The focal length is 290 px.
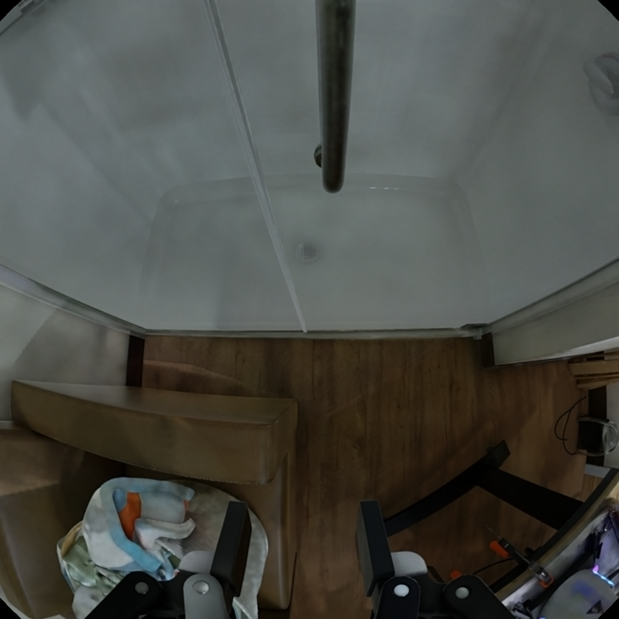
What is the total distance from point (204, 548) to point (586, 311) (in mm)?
1001

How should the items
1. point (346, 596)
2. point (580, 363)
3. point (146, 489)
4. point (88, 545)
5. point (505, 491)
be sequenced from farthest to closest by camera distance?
point (580, 363) → point (346, 596) → point (505, 491) → point (146, 489) → point (88, 545)

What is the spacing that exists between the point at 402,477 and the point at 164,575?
988 millimetres

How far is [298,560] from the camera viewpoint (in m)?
0.935

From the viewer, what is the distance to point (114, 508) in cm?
27.0

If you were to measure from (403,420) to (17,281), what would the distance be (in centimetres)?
141.4

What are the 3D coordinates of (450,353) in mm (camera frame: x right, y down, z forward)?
(607, 189, 1147)

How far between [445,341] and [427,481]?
612 millimetres

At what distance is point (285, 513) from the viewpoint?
24.47 inches

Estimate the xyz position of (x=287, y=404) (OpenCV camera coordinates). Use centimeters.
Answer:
(-6.5, 27.3, 81.1)

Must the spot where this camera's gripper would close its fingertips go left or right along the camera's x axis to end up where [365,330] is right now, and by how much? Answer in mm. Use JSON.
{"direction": "right", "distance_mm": 226}

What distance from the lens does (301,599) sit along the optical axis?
2.852 feet

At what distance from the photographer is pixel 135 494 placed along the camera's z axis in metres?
0.334

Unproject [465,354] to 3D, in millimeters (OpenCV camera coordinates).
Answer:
(685, 196, 1141)

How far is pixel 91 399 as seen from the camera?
0.460 metres

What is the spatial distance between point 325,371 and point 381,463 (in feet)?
1.479

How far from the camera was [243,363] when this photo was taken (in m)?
1.176

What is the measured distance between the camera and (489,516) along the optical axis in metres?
0.930

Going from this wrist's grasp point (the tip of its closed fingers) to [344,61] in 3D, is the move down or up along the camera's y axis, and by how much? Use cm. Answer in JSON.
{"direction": "up", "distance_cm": 21.9}

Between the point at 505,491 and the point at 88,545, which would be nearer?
the point at 88,545

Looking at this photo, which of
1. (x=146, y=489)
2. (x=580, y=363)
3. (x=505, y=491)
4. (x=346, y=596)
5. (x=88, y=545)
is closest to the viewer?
(x=88, y=545)

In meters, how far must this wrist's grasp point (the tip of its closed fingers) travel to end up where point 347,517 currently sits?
1.187

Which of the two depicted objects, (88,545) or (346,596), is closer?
(88,545)

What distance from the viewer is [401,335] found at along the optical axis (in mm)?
1148

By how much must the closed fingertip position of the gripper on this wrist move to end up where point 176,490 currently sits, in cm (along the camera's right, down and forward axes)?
(-22.9, 22.8, 29.9)

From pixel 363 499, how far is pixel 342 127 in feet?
4.096

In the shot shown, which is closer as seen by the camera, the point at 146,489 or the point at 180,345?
the point at 146,489
